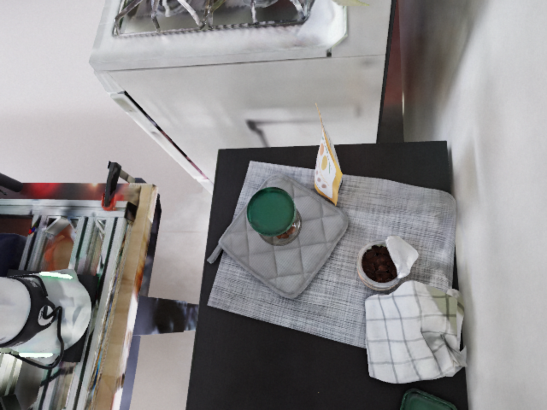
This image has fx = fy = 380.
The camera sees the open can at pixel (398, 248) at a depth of 0.667 m.
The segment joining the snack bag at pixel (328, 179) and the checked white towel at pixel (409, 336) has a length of 0.298 m.
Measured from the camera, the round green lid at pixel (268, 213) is 0.687 m away.
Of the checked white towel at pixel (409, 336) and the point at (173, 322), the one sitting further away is the point at (173, 322).
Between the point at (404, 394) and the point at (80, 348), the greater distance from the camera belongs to the point at (80, 348).
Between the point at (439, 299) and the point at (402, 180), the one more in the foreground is the point at (439, 299).
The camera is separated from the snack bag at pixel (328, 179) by 0.696 m.
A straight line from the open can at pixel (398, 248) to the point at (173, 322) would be 0.671 m long.
